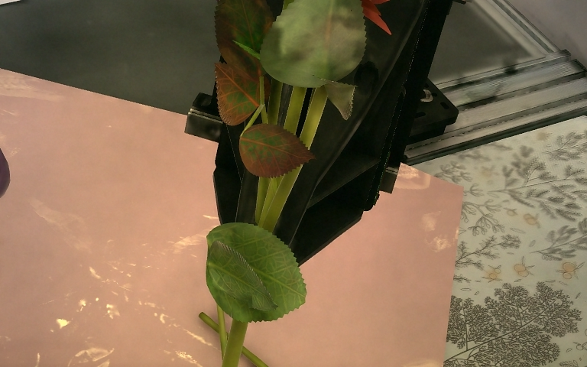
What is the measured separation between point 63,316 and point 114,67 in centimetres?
32.7

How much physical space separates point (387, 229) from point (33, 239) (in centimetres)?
31.2

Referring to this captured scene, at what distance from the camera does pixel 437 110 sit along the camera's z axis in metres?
1.14

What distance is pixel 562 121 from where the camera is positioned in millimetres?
1193

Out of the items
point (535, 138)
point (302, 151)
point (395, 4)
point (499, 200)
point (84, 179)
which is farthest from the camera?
point (535, 138)

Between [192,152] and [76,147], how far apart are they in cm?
10.5

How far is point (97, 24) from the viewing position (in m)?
1.18

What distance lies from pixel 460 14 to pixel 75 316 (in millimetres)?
629

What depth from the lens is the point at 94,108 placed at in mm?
1082

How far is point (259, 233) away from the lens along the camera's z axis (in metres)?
0.33

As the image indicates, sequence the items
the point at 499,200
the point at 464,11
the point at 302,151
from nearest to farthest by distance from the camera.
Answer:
the point at 302,151 < the point at 499,200 < the point at 464,11

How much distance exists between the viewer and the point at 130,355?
881 millimetres

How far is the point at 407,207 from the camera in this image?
41.56 inches

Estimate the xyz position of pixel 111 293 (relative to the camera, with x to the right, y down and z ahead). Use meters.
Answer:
(-0.147, 0.088, 0.921)

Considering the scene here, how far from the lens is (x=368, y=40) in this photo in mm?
364

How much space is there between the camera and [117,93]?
111.1cm

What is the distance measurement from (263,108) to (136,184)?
708 mm

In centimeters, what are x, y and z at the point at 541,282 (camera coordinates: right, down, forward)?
(22.1, 8.8, 101.9)

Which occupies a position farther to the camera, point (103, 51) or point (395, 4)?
point (103, 51)

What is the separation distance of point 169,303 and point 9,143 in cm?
22.9

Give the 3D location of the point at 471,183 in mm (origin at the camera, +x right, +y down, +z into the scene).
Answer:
(171, 0, 1099)

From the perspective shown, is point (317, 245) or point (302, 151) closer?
point (302, 151)

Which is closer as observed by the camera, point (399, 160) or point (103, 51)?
point (399, 160)
